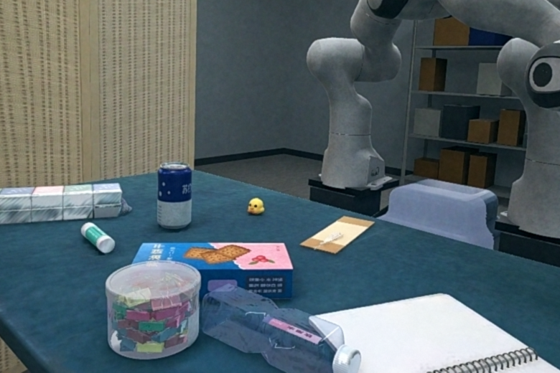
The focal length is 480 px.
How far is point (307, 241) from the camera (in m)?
0.86
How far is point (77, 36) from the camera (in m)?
1.59
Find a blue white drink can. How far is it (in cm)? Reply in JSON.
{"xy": [176, 217], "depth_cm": 89.0}
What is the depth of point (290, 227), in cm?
94.2
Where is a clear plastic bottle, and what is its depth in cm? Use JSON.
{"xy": [251, 313], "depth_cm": 50.5}
